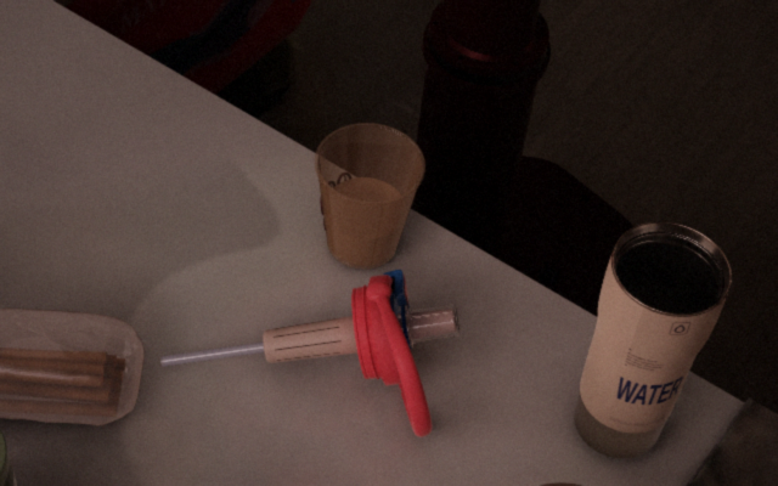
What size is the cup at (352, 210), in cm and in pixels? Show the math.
Physical span ~ 12.3 cm
Endpoints: (335, 257), (384, 125)
Span in the image = sqrt((384 - 335)**2 + (257 - 125)**2) = 141 px
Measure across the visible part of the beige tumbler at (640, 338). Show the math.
Physical span ~ 7.4 cm
Endpoints: (597, 324), (695, 356)
Span in the image = sqrt((695 - 597)**2 + (356 - 324)**2) = 103 px
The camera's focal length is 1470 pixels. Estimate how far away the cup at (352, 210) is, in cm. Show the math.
Distance = focal length * physical span / span in the image = 1470 * 12.3 / 141 = 128.2 cm
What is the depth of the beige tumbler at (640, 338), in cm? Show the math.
Distance = focal length * physical span / span in the image = 1470 * 7.4 / 103 = 105.6 cm
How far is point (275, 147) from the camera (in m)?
1.362
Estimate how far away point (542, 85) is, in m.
2.644
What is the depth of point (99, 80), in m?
1.401
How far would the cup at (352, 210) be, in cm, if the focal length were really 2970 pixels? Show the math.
Distance = focal length * physical span / span in the image = 2970 * 12.3 / 141 = 259.1 cm
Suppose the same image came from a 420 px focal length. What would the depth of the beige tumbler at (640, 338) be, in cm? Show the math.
Distance = focal length * physical span / span in the image = 420 * 7.4 / 103 = 30.2 cm
